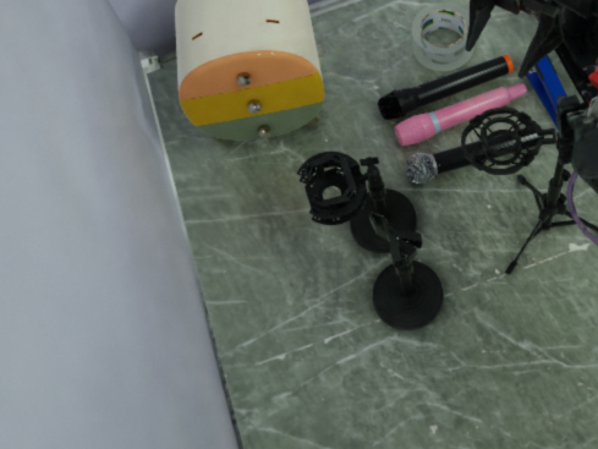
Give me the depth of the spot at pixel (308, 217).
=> 1.39 meters
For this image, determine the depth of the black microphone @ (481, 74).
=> 1.41 meters
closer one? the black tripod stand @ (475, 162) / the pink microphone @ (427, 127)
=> the black tripod stand
